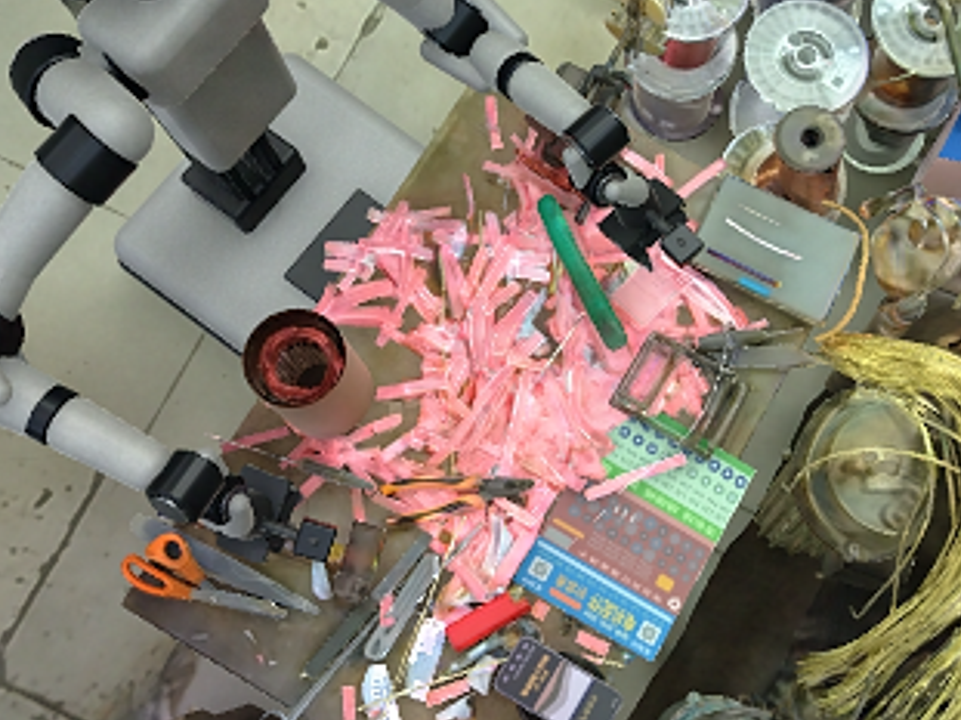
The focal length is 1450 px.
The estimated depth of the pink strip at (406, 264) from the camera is 6.5 feet.
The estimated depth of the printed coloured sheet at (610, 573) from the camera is 6.2 feet.
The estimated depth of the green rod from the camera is 6.5 feet.
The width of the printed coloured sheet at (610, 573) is 0.7 feet.
